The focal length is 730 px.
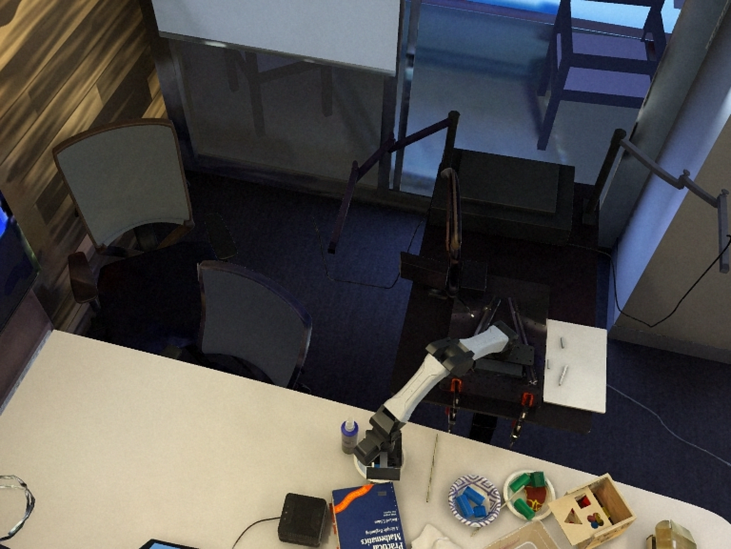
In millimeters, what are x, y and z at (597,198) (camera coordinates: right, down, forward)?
(808, -264, 2541)

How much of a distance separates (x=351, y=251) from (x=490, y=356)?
5.108ft

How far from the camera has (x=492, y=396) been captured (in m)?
2.169

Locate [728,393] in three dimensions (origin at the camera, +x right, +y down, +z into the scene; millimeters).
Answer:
(1605, 524, 3220)

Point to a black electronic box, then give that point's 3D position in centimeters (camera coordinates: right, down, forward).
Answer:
(294, 525), at (-19.6, 69.3, 201.3)

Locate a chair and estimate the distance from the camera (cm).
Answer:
(259, 323), 256.7 cm

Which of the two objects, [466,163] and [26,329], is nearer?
[26,329]

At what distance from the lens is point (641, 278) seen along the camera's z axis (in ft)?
9.900

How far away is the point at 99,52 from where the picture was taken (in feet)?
9.704

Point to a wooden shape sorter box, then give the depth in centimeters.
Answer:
(580, 531), 196.1 centimeters

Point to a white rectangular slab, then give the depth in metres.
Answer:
(573, 388), 2.193 metres

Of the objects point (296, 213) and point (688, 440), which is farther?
point (296, 213)

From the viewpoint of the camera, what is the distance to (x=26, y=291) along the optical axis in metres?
2.173

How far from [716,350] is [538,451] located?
961 millimetres

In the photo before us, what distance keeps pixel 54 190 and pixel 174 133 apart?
55.0 centimetres

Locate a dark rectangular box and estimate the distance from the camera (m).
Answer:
(474, 222), 2.538 m

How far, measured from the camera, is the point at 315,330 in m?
3.372

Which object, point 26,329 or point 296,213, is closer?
point 26,329

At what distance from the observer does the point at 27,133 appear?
2.608 meters

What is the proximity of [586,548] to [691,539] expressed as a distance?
0.960ft

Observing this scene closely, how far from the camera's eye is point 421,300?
7.856ft

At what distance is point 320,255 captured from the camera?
3.637 meters
